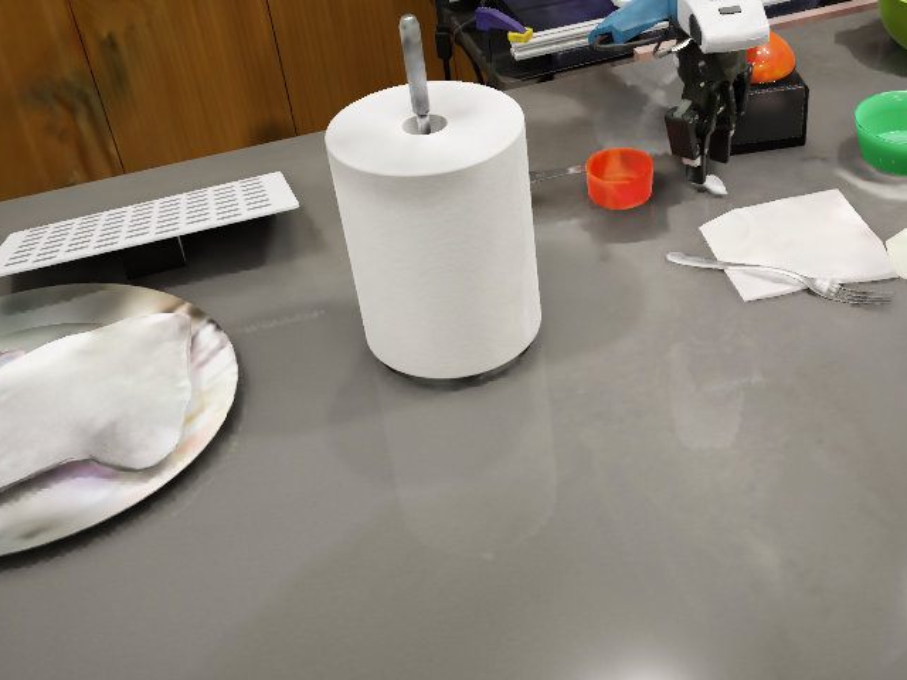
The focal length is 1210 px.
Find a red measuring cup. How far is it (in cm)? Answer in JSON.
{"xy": [622, 182], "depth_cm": 126.8}
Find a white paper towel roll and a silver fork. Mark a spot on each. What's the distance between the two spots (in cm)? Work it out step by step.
White paper towel roll: pixel (434, 269), depth: about 99.8 cm
Silver fork: pixel (819, 284), depth: about 115.3 cm
Difference across the image: about 35.5 cm
Depth difference = 115.3 - 99.8 = 15.5 cm
Total distance = sqrt(difference across the image^2 + depth difference^2) = sqrt(35.5^2 + 15.5^2) = 38.7 cm
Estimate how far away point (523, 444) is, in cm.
101.7
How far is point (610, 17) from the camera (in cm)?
119.9
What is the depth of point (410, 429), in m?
1.04
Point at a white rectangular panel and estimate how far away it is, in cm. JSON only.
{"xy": [136, 245], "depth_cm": 123.6}
